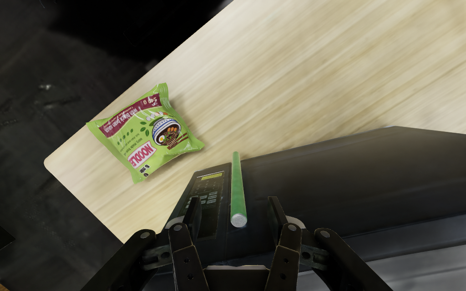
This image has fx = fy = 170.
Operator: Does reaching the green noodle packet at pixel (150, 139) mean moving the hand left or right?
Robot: Left, I think.
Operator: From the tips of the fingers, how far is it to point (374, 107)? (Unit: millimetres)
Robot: Around 384 millimetres, I'd say.
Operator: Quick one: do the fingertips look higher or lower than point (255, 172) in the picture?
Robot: In the picture, the fingertips appear lower than point (255, 172).
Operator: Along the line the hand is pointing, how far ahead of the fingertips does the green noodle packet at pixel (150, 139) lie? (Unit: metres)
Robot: About 0.173 metres along the axis.
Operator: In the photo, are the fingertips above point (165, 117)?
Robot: No.
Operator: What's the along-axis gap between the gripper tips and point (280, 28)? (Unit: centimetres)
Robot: Point (280, 28) is 22.8 centimetres ahead.
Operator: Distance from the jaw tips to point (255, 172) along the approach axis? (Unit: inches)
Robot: 5.2 inches or so.
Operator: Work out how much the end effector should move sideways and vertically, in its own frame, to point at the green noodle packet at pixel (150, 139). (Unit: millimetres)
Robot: The gripper should go 157 millimetres to the left and 26 millimetres up.
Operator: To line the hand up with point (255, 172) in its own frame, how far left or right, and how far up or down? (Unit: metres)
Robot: The alignment correction needed for point (255, 172) in the gripper's frame is 0.038 metres to the right and 0.025 metres down.
